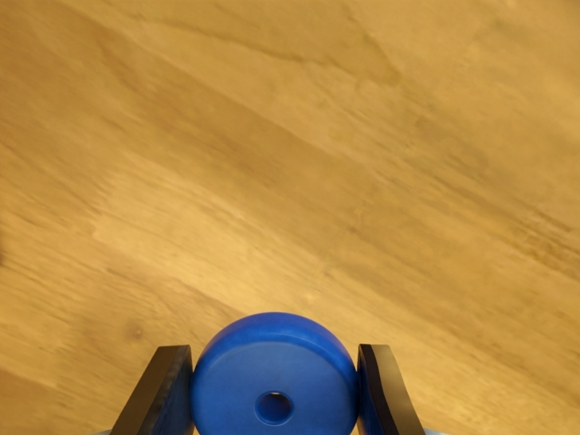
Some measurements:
distance camera the spot at pixel (467, 41) -> Approx. 6 inches
The spot at pixel (98, 420) vs the spot at pixel (525, 196), which is nearer the lens? -> The spot at pixel (525, 196)
How far from the camera would you say the spot at pixel (476, 47) is? -> Approx. 6 inches
How far away does the spot at pixel (459, 251) sit from the point where this was shot? -> Approx. 7 inches
How far away does the spot at pixel (149, 297) sit from the point where this was shot? -> Approx. 7 inches
Kindly provide the distance between the spot at pixel (459, 251) and the spot at pixel (476, 47). -> Approx. 3 inches
